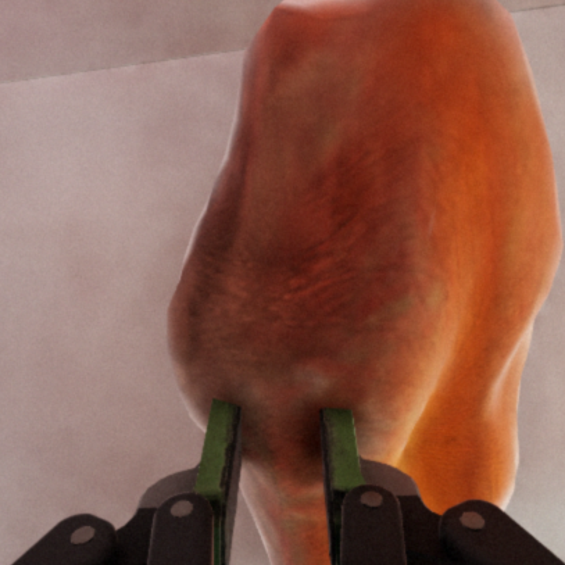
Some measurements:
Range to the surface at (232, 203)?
about 17.1 centimeters
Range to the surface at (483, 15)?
about 15.3 centimeters
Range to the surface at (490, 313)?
about 15.8 centimeters
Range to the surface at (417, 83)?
about 14.2 centimeters
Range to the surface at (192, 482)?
about 12.5 centimeters
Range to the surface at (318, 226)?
about 15.2 centimeters
